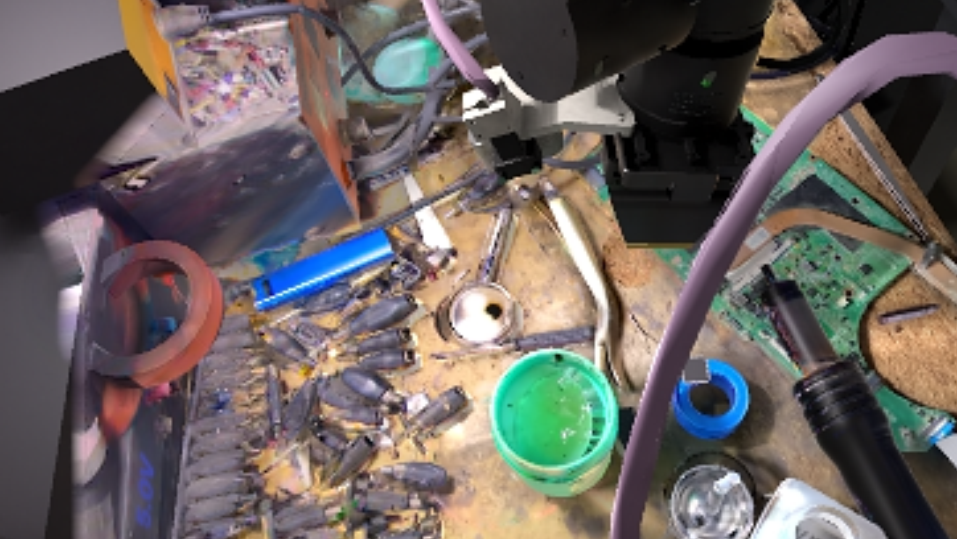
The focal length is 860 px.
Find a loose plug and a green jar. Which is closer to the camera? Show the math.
Loose plug: pixel (307, 402), depth ≈ 50.0 cm
Green jar: pixel (559, 426), depth ≈ 43.7 cm
Comparison: 43.7 < 50.0
Answer: green jar
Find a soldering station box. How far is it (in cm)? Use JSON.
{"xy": [17, 91], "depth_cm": 37.0}
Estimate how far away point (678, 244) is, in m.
0.437
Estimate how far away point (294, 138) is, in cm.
47.1
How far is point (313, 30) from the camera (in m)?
0.546
